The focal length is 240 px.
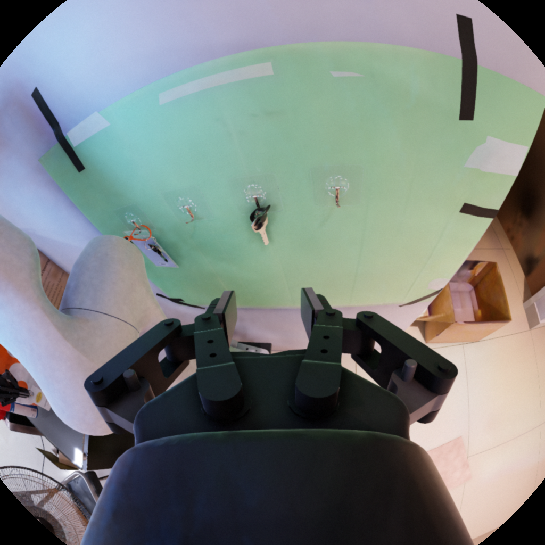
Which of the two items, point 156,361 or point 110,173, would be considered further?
point 110,173

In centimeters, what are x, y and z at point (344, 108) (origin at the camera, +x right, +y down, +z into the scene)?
(6.3, -14.4, 16.4)

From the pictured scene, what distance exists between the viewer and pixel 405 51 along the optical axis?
0.105 meters

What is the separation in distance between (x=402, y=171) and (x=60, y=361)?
15.05 inches

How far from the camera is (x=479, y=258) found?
110.3 centimetres

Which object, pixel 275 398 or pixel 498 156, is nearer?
pixel 275 398

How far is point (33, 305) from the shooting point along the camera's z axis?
0.123 metres

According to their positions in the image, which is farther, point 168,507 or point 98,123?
point 98,123

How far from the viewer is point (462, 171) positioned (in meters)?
0.189

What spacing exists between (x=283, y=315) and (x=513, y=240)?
1.802 meters

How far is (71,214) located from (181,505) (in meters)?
0.469

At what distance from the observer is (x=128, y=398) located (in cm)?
6.4

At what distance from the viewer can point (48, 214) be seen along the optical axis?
0.976 feet

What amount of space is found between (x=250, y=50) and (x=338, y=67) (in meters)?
0.070

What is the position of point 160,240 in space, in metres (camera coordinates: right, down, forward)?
(-0.183, -0.052, 0.355)

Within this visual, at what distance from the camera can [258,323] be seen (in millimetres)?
676

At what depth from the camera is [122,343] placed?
0.204 metres
